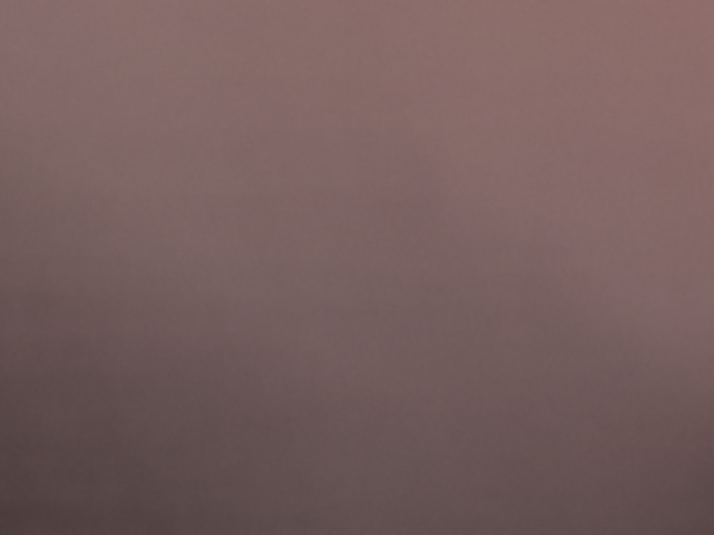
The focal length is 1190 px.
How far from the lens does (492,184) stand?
6.5 centimetres

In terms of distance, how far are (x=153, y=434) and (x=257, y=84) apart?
0.073ft

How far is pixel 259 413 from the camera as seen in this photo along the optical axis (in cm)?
7.1

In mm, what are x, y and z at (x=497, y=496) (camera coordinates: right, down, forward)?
(9, 14, 71)

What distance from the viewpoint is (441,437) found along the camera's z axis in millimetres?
70

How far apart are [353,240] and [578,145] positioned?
0.044 ft

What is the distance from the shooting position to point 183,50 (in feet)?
0.209

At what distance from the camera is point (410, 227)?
0.217ft

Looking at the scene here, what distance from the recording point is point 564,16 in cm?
6.2

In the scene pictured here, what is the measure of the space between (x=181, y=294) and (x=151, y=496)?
0.013m

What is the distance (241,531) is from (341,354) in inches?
0.53

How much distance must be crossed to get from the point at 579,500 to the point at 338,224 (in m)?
0.022

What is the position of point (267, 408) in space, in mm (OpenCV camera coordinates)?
(-5, 8, 70)

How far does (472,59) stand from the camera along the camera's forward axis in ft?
0.206

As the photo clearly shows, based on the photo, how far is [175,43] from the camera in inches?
2.51

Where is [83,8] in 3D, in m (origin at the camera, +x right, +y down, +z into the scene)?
(-0.014, -0.013, 0.064)

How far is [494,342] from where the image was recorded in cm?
6.8
